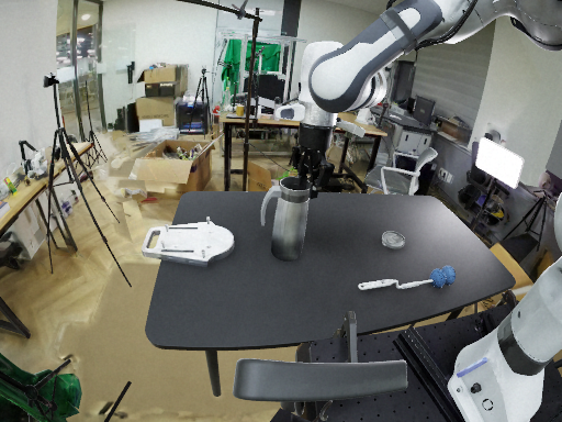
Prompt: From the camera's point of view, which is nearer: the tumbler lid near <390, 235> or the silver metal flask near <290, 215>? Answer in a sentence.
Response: The silver metal flask sits closer.

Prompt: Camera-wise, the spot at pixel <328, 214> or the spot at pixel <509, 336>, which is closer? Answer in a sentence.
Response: Pretty sure it's the spot at pixel <509, 336>.

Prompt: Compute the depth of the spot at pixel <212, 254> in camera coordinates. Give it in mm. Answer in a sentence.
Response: The spot at pixel <212, 254> sits about 695 millimetres away.

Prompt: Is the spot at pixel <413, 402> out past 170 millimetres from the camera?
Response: yes

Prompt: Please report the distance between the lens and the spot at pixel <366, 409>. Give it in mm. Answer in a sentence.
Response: The depth is 311 millimetres.

